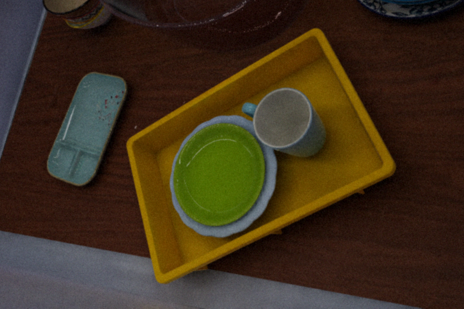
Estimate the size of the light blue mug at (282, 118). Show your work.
Actual size ≈ 10.4 cm
Opposite edges: (268, 93), (305, 157)
Size in the image = √((305 − 268)² + (157 − 93)²) = 74 px
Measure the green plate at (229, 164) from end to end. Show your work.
Actual size ≈ 15.5 cm
Opposite edges: (219, 123), (219, 225)
Size in the image = 225 − 123 = 102 px
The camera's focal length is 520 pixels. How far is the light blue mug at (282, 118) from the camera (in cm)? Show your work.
Depth = focal length × actual size ÷ size in the image = 520 × 10.4 ÷ 74 = 73.1 cm
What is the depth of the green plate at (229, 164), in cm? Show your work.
Depth = focal length × actual size ÷ size in the image = 520 × 15.5 ÷ 102 = 79.0 cm
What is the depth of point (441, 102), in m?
0.695
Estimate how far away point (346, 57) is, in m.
0.791
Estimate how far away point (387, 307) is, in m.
0.642
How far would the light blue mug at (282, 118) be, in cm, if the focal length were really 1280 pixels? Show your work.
Depth = focal length × actual size ÷ size in the image = 1280 × 10.4 ÷ 74 = 179.9 cm
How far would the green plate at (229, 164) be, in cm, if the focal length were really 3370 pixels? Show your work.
Depth = focal length × actual size ÷ size in the image = 3370 × 15.5 ÷ 102 = 512.1 cm
